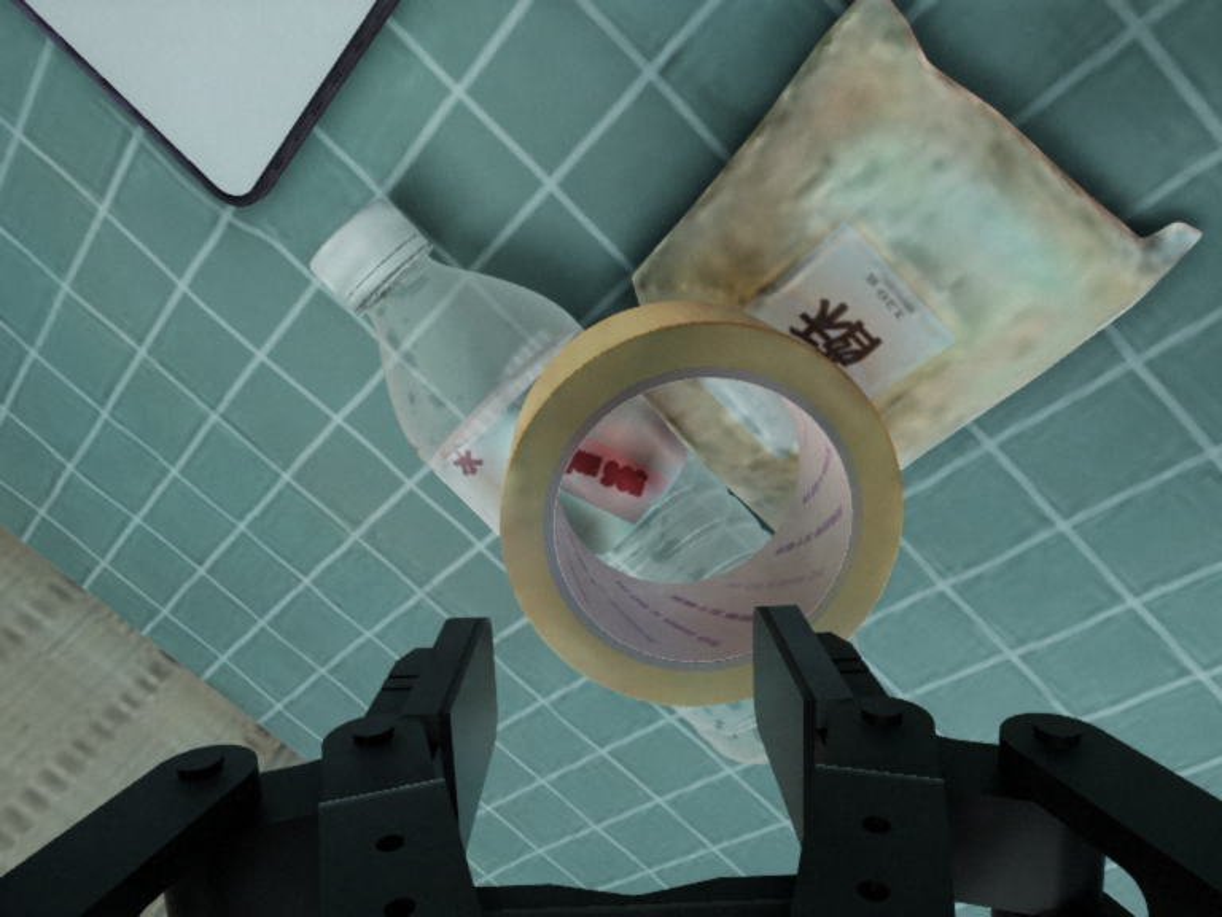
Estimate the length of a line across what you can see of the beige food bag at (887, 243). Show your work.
True size ≈ 10.4 cm
Edges: (747, 139), (1051, 365)
Size in pixels = √((1051 - 747)² + (365 - 139)²) = 379 px
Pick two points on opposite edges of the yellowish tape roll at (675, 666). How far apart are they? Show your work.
True size ≈ 9.9 cm
Edges: (517, 420), (876, 600)
Size in pixels = √((876 - 517)² + (600 - 420)²) = 402 px
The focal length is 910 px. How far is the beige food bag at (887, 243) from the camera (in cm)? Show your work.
Distance = focal length · true size / size in pixels = 910 · 10.4 / 379 = 25.0 cm
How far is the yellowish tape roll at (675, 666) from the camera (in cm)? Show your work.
Distance = focal length · true size / size in pixels = 910 · 9.9 / 402 = 22.4 cm
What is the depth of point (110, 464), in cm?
42.2
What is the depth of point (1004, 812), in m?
0.101
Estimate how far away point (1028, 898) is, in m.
0.102
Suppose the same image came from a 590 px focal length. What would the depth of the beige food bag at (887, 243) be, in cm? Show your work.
Distance = focal length · true size / size in pixels = 590 · 10.4 / 379 = 16.2 cm
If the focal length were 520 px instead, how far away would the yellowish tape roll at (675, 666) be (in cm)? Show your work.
Distance = focal length · true size / size in pixels = 520 · 9.9 / 402 = 12.8 cm
